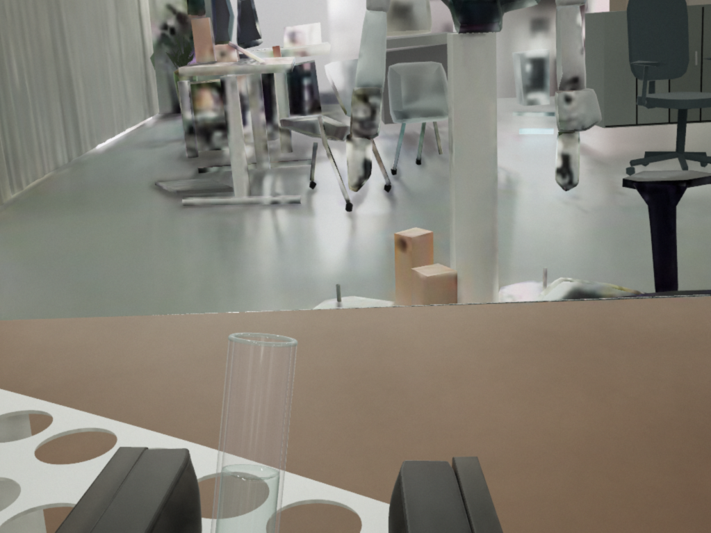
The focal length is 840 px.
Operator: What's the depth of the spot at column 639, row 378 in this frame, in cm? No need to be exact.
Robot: 52 centimeters.
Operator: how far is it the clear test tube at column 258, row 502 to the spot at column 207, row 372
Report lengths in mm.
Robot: 382 millimeters.
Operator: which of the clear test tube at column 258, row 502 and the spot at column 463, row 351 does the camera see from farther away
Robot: The spot at column 463, row 351.
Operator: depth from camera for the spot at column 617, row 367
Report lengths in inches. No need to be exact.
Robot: 21 inches.
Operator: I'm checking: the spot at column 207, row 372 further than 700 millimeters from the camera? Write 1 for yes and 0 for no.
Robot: 0
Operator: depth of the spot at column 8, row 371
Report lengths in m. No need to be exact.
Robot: 0.56 meters.
